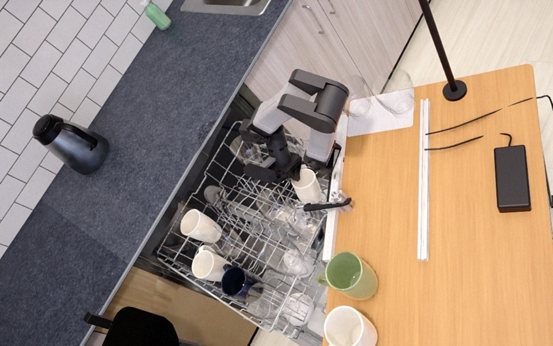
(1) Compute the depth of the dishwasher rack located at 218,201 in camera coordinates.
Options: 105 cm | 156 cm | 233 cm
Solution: 156 cm
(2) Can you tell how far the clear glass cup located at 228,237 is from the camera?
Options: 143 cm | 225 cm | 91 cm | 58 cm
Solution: 143 cm
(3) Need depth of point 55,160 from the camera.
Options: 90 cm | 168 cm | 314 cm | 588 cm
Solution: 168 cm
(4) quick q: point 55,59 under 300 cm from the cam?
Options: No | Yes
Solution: Yes
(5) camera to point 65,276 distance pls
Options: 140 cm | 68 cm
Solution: 140 cm
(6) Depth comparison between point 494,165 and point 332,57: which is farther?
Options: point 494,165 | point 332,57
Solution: point 332,57
